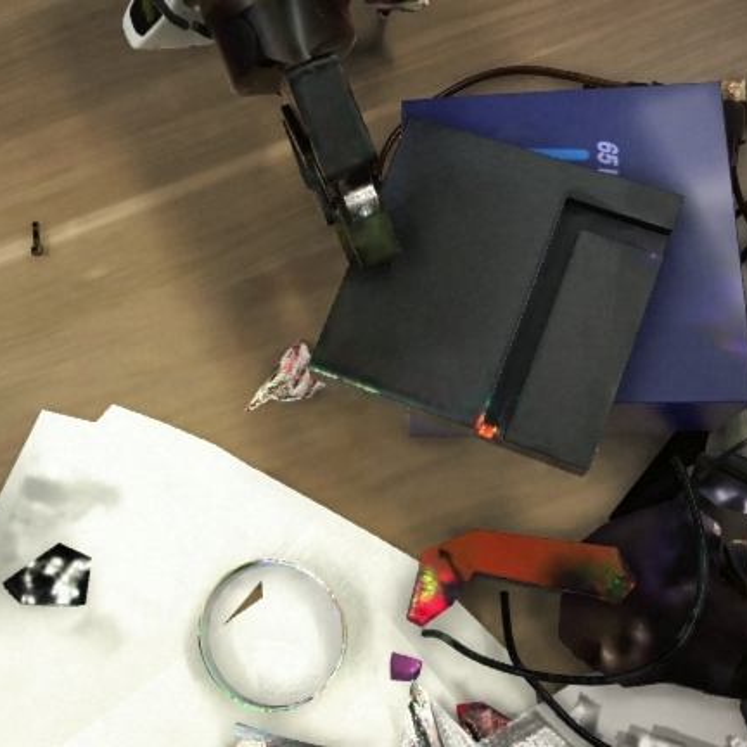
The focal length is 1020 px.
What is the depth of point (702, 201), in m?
0.534
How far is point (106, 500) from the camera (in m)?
0.625
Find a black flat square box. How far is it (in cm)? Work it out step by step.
Location: (472, 339)
Edge pixels: (445, 426), (544, 154)
Apparent span = √((544 - 445)² + (426 - 154)²) = 289 px
Real span ≈ 15.5 cm
Depth = focal length · real span / apparent span = 1020 · 15.5 / 289 = 54.7 cm
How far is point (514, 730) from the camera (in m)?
0.548
